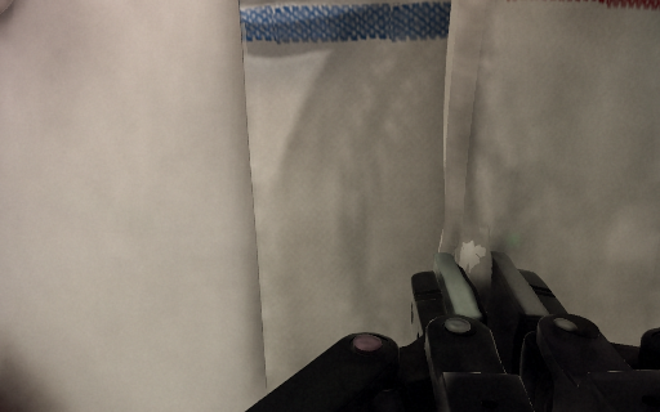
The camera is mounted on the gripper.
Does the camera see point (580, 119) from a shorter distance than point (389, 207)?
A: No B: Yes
B
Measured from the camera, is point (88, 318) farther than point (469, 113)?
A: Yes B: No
A
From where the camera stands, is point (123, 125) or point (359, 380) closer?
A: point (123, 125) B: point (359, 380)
B
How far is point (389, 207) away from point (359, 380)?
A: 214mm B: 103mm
B
